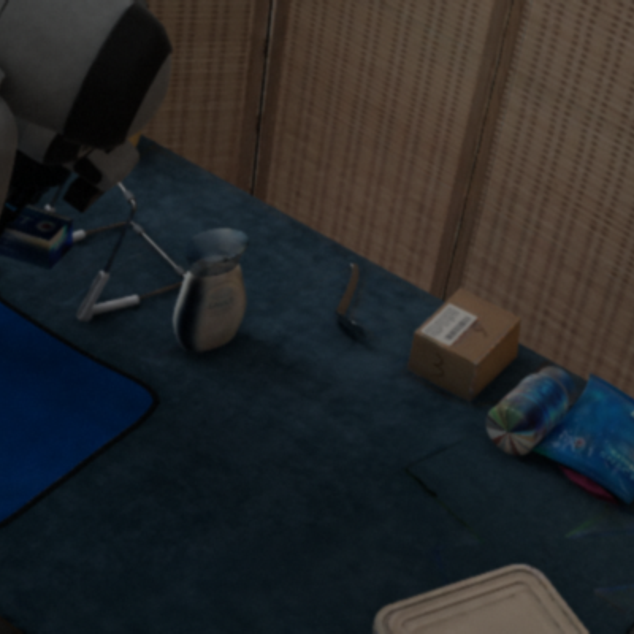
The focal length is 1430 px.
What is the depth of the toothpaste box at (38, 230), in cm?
158.3
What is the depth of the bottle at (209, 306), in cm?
175.6
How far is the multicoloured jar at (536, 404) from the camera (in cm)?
165.5
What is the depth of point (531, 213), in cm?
247.1
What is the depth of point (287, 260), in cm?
185.9
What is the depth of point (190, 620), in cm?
137.9
